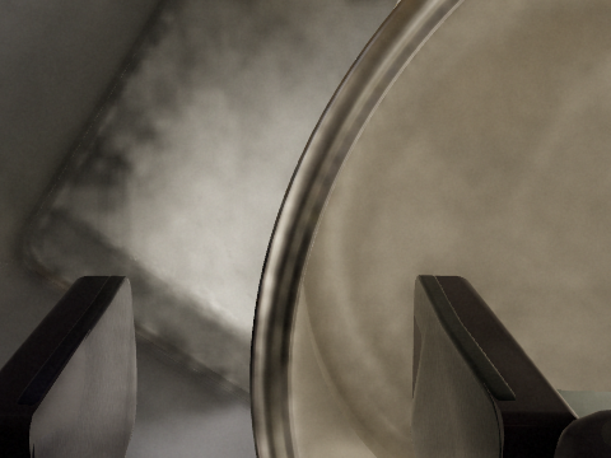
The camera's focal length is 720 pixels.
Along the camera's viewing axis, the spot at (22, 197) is thirteen centimetres out.
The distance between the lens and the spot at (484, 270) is fourteen centimetres.
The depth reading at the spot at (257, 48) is thirteen centimetres.
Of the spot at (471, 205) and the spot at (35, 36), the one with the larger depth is the spot at (471, 205).
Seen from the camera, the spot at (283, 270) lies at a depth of eight centimetres.
